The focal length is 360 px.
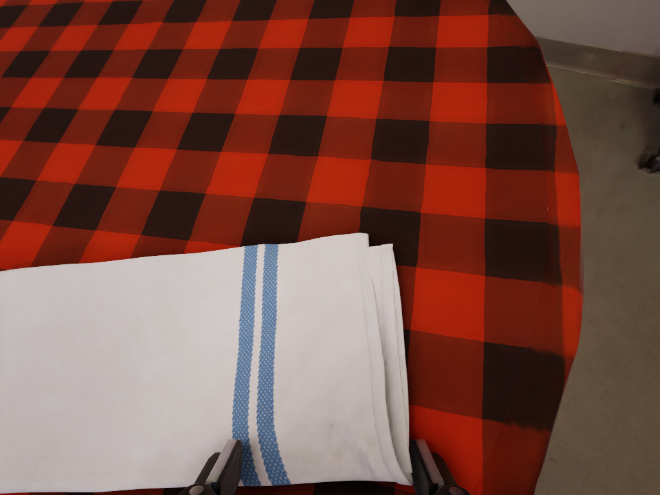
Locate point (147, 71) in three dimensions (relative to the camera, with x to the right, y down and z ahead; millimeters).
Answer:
(-178, -171, 349)

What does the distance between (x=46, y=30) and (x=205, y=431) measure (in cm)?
47.7

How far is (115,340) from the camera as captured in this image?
0.233 meters

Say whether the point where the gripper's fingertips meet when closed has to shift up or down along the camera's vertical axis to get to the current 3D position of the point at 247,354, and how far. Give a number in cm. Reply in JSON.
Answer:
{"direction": "up", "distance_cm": 4.2}

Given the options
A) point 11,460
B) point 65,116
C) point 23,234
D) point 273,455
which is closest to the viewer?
point 273,455

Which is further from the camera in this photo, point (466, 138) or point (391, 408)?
point (466, 138)

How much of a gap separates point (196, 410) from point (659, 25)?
1.453 metres

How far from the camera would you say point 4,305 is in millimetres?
250

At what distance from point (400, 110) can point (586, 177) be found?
1.021m

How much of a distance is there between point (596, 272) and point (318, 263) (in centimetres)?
98.2

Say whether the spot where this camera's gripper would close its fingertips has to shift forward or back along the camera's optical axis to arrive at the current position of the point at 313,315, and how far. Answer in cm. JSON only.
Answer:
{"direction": "forward", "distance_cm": 2.2}

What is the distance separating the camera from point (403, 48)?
31.1cm

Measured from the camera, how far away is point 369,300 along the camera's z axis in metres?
0.214

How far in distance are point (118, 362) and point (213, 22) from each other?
33.5 centimetres

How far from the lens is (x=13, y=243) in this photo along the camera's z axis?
0.934 ft

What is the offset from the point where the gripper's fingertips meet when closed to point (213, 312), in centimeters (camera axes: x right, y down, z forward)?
(-7.2, -6.5, 3.4)

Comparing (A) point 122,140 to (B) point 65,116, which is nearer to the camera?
(A) point 122,140

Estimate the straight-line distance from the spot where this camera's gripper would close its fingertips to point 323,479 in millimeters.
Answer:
19

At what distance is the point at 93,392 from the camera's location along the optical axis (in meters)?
0.220

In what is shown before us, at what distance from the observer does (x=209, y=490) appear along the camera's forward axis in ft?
0.458

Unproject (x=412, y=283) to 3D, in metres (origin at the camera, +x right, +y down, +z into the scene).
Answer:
(0.052, 0.022, 0.224)

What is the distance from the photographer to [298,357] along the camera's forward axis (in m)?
0.206

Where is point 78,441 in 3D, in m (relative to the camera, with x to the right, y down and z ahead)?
(-0.147, 0.113, 0.209)

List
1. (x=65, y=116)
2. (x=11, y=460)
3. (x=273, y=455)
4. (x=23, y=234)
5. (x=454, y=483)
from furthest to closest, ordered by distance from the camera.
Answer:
1. (x=65, y=116)
2. (x=23, y=234)
3. (x=11, y=460)
4. (x=273, y=455)
5. (x=454, y=483)

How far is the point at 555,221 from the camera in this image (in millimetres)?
227

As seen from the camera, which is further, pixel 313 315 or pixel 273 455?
pixel 313 315

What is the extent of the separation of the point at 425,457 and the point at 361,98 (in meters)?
0.255
